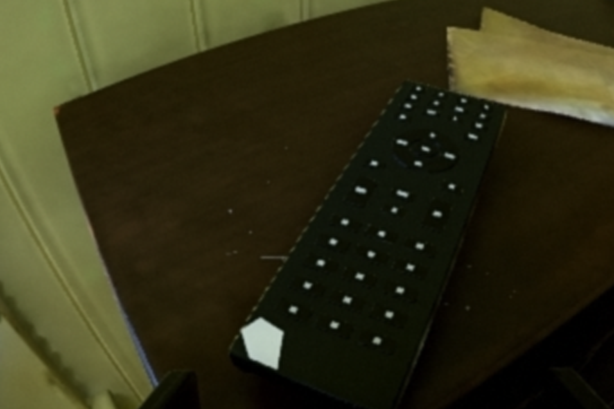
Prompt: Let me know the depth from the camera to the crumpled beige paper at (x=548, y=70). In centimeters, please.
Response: about 29.2 cm

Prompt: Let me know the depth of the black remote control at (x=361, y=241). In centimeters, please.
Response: about 17.7 cm

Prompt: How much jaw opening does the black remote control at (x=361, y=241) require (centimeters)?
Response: about 5.1 cm

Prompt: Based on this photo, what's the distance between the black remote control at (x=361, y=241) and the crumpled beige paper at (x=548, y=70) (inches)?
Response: about 7.7 in

